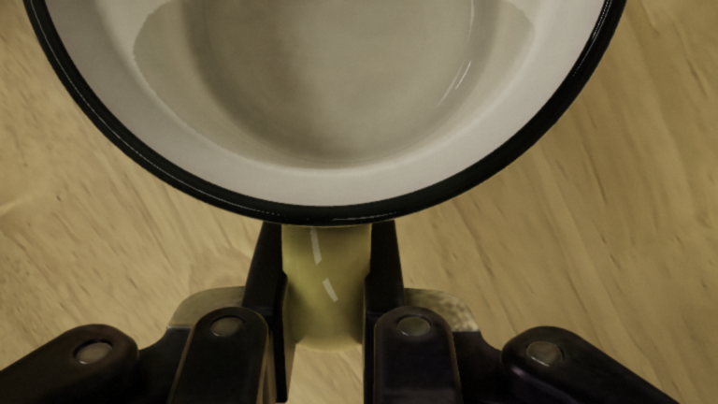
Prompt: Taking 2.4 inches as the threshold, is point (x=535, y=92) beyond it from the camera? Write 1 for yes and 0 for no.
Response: 1

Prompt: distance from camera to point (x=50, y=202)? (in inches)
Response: 10.2 inches.

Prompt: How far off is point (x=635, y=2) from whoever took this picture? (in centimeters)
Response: 24.5 centimeters.

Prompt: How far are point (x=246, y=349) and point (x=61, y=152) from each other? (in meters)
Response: 0.191 meters.

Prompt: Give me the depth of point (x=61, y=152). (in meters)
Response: 0.256 meters.

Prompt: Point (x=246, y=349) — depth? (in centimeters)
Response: 9.6 centimeters.

